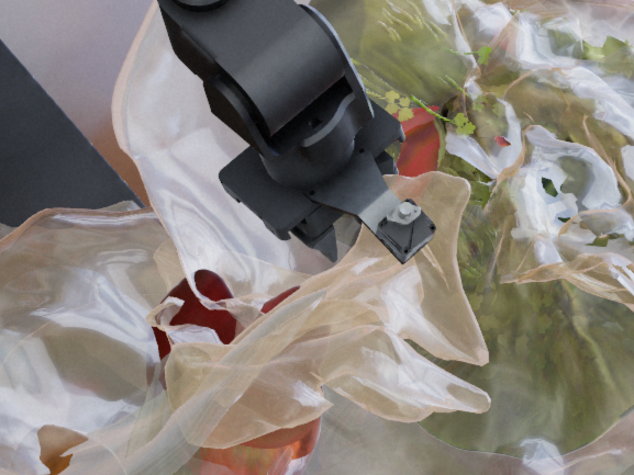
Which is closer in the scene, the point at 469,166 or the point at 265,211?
the point at 265,211

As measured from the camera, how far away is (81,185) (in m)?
1.889

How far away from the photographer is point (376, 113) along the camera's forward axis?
1.050m

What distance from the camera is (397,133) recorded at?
1.039 metres

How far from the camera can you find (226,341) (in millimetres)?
1184

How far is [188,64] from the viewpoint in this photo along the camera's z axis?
101.2 centimetres

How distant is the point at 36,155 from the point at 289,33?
98.8 centimetres

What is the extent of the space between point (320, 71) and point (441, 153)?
26.1cm

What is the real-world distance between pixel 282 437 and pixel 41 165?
824 mm

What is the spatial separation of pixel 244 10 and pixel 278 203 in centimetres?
12.7

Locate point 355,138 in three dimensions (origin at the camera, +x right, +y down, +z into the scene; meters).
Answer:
(0.023, -0.060, 1.044)

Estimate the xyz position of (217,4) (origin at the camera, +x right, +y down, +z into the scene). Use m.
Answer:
(-0.056, -0.131, 0.962)

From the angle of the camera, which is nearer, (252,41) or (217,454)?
(252,41)

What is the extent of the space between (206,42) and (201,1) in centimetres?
2.3

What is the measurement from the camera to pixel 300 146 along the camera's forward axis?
0.992 m

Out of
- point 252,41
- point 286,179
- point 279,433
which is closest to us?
point 252,41

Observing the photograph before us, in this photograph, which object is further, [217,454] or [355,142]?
[217,454]

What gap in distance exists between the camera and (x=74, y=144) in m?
1.903

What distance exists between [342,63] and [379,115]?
0.273 feet

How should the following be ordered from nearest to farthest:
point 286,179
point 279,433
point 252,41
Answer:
1. point 252,41
2. point 286,179
3. point 279,433

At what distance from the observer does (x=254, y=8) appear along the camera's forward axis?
0.966m

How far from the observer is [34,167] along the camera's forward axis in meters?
1.896

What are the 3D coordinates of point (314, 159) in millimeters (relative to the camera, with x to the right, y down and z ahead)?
(-1, -45, 1000)
